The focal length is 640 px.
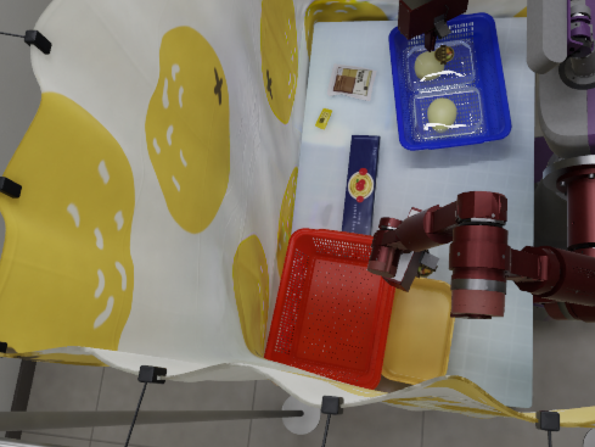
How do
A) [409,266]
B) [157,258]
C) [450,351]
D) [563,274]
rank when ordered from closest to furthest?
[563,274], [157,258], [409,266], [450,351]

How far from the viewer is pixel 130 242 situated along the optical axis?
867mm

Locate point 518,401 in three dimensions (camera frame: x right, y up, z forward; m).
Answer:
(0.500, -0.401, 1.444)

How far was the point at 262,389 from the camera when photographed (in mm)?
2321

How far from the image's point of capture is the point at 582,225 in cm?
107.7

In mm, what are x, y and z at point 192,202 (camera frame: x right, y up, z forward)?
(-169, 34, 1050)

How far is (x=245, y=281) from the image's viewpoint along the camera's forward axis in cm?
129.4

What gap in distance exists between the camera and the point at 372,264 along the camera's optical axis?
115.7cm

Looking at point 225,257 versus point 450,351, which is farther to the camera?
point 450,351

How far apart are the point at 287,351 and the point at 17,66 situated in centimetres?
155.0

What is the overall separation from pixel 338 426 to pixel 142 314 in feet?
4.949

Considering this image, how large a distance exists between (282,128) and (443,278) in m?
0.530

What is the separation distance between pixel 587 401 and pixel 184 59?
1.760m

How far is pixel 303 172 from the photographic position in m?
1.711

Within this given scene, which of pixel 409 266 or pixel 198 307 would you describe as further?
pixel 409 266

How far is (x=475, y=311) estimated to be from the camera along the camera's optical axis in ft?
2.567

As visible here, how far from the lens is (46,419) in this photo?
2.657 ft
